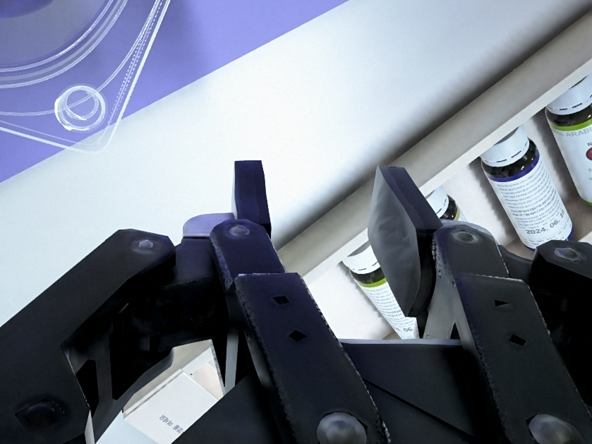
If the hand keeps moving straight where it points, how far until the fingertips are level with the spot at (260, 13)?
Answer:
Approx. 9.3 cm.
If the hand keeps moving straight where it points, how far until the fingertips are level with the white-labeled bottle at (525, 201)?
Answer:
Approx. 10.2 cm.
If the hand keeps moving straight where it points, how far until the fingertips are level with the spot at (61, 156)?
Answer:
Approx. 7.8 cm.
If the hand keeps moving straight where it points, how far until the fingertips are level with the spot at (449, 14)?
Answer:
Approx. 11.6 cm.
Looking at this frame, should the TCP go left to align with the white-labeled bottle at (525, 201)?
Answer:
No.
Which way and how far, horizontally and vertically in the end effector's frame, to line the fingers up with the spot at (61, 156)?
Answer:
Left: 8.5 cm, down: 2.0 cm.
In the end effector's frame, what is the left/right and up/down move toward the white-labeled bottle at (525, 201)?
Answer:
Right: 11.4 cm, down: 5.4 cm.
